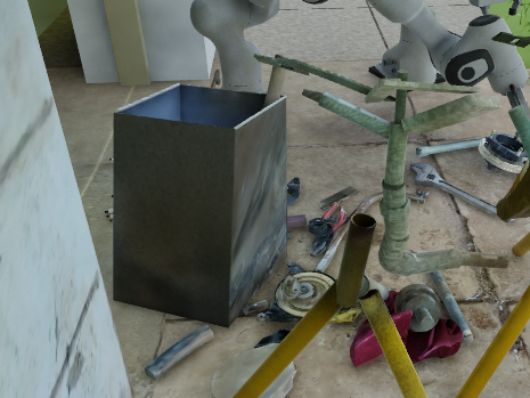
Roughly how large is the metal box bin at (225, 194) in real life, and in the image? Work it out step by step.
True size ≈ 44.0 cm
Edges: (200, 85), (200, 321)
Apparent size = 321 − 85 = 236 px
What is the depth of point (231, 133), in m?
0.943
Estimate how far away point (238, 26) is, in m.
1.519
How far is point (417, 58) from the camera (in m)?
1.916
